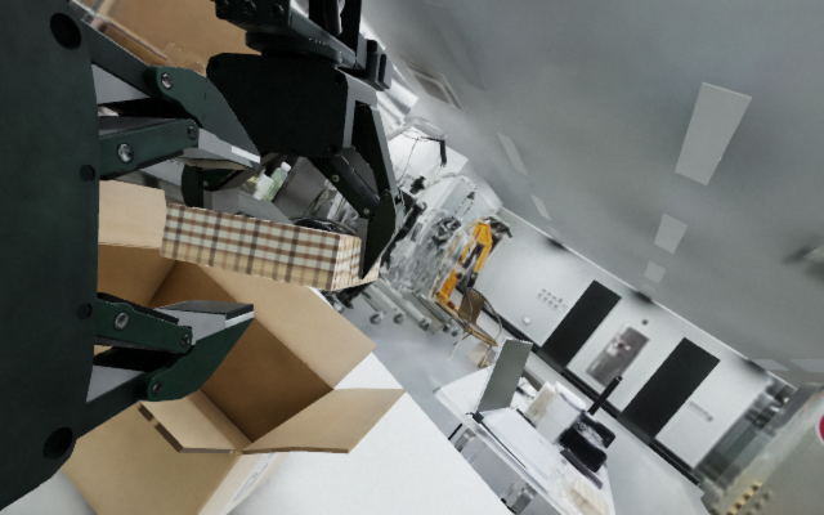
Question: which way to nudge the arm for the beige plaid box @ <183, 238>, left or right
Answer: left

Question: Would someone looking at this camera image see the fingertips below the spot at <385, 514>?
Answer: no

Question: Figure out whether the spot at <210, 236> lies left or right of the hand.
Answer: left

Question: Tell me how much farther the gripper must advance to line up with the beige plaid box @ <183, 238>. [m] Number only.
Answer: 0.044

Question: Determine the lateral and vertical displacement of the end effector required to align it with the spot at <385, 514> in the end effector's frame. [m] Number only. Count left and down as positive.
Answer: -0.029, +0.293

